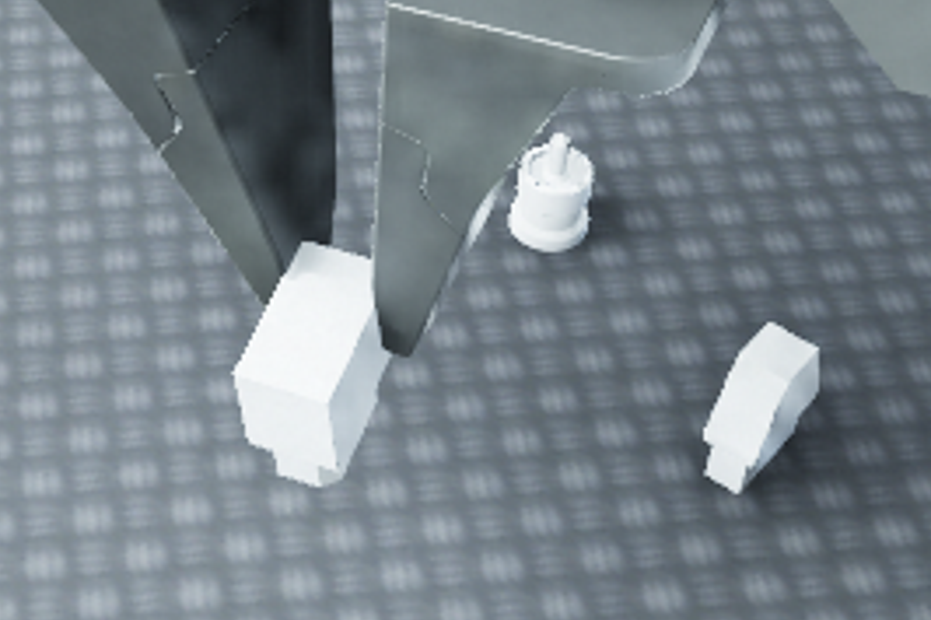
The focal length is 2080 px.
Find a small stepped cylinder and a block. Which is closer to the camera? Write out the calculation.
Small stepped cylinder: pixel (547, 222), depth ≈ 38.9 cm
Block: pixel (327, 383), depth ≈ 24.7 cm
Depths: 24.7 < 38.9
Closer to the camera: block
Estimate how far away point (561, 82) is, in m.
0.198
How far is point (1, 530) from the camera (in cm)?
34.7
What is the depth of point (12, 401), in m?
0.367
